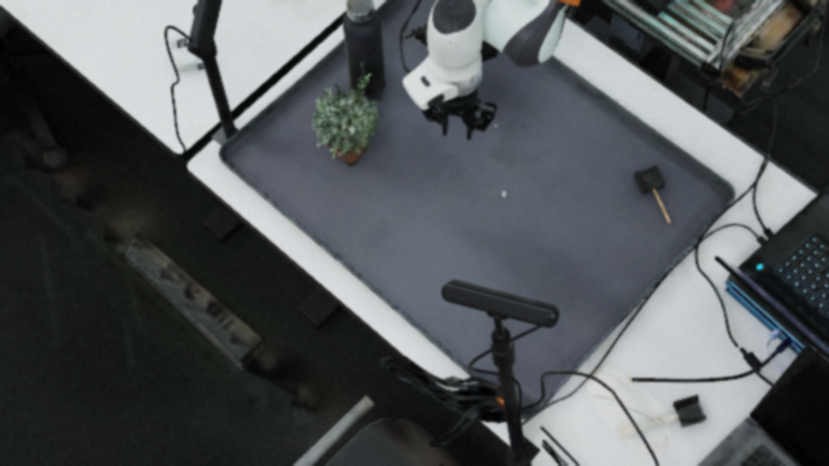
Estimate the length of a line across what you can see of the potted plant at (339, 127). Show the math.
Actual size ~ 12.2 cm
Edges: (316, 135), (378, 114)
Size in pixels = sqrt((378 - 316)**2 + (135 - 114)**2) = 65 px
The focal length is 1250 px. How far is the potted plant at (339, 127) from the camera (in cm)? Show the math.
Depth = focal length * actual size / size in pixels = 1250 * 12.2 / 65 = 234.6 cm
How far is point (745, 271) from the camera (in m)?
2.27
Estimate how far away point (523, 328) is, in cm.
225.9
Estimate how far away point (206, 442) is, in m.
2.90
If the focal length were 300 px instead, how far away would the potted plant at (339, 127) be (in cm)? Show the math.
Depth = focal length * actual size / size in pixels = 300 * 12.2 / 65 = 56.3 cm
